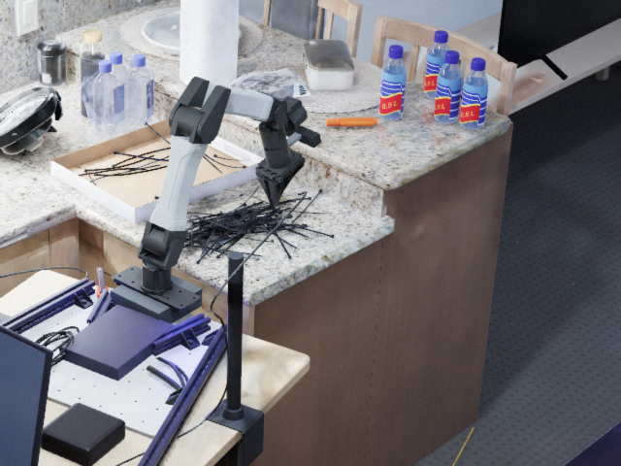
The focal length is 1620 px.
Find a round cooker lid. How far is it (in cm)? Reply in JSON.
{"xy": [16, 132], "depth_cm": 392.4}
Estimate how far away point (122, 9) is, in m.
4.58
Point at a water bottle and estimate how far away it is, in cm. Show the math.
Location: (470, 100)
Edges: (470, 129), (479, 57)
Size in pixels = √((479 - 470)² + (129 - 57)²) = 73 px
Real size ≈ 18.2 cm
Depth = focal length · real size / size in pixels = 1620 · 18.2 / 73 = 403.9 cm
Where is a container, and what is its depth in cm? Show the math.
Location: (328, 60)
Edges: (303, 65), (354, 65)
Size in pixels = 354 - 303 = 51 px
Real size ≈ 13.7 cm
Depth = focal length · real size / size in pixels = 1620 · 13.7 / 51 = 435.2 cm
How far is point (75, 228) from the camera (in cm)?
389.1
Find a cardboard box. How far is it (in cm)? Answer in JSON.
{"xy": [130, 204], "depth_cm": 382.9}
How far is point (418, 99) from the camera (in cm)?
416.6
